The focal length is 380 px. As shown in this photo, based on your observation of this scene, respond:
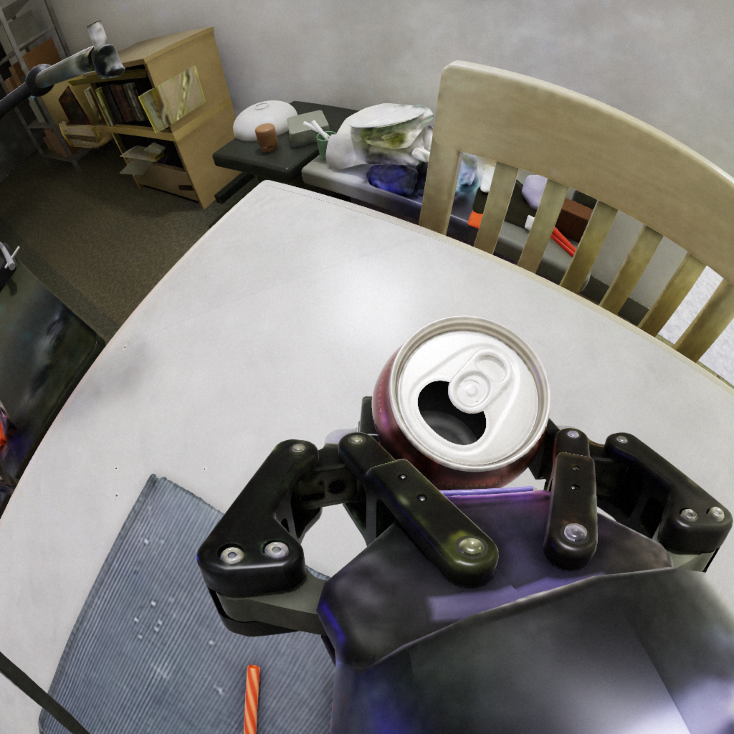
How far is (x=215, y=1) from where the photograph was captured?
2.810 ft

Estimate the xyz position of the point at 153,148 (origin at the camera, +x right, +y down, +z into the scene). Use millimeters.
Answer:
(-955, -978, 1288)

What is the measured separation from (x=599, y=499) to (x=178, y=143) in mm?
1680

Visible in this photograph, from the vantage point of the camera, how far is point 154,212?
5.132 feet

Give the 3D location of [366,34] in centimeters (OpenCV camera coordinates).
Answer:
(-0.1, -102.1, 83.6)

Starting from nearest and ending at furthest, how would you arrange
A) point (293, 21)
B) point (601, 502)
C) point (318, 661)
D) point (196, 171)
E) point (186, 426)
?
point (601, 502) → point (318, 661) → point (186, 426) → point (293, 21) → point (196, 171)

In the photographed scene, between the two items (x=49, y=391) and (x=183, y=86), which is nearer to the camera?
(x=49, y=391)

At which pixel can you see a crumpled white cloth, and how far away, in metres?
(353, 146), 0.830 metres

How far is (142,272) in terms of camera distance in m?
1.374

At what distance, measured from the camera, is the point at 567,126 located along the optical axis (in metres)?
0.285

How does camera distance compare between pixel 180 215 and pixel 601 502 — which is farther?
pixel 180 215

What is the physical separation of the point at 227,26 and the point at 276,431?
160.4cm

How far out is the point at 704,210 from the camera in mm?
252

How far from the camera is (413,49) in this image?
2.697ft

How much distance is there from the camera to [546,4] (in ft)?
1.733

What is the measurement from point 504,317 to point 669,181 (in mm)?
243

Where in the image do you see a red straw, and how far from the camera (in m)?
(252,728), 0.159 m

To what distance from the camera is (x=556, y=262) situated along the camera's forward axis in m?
0.736

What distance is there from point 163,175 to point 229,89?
0.519m

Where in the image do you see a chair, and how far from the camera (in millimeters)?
(588, 160), 298 millimeters
